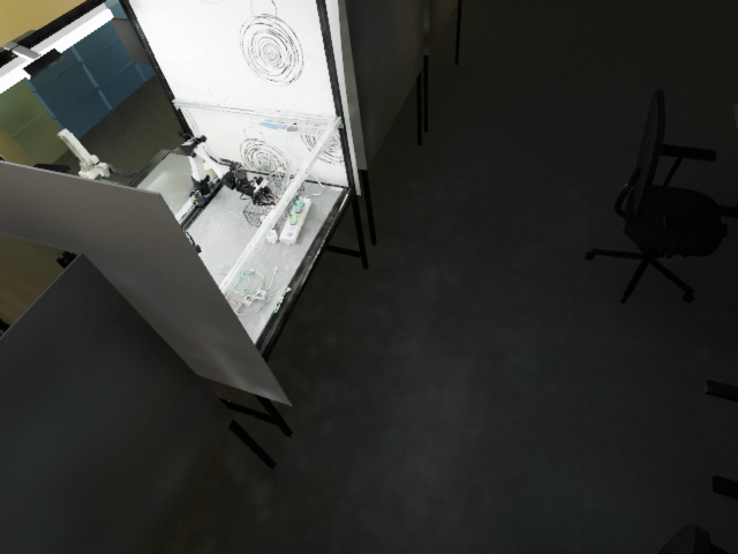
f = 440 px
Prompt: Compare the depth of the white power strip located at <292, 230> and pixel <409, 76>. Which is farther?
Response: pixel <409, 76>

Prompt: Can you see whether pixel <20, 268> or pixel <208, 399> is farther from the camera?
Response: pixel <208, 399>

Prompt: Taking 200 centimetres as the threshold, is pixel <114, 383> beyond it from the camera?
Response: no

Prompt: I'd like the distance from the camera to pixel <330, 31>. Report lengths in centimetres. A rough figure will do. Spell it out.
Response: one hundred eighty-four centimetres

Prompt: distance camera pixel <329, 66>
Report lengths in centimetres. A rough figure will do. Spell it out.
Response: one hundred ninety-four centimetres

